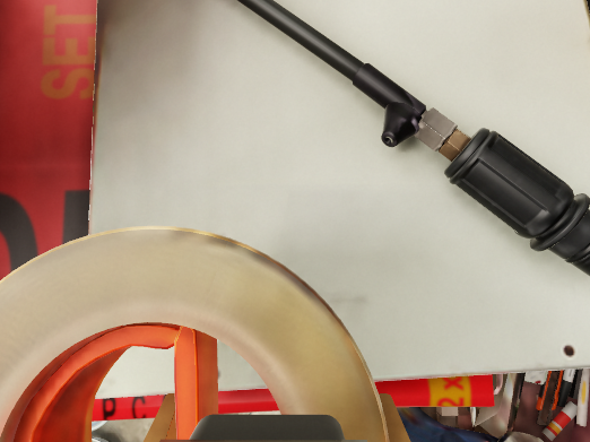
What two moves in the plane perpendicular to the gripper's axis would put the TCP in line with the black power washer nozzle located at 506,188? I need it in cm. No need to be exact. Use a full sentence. It's 12 cm to the right and 4 cm up in the gripper's frame.
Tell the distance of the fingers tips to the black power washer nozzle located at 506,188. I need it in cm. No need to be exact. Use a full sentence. The straight-line distance between the gripper tips and the black power washer nozzle located at 506,188 is 17 cm.
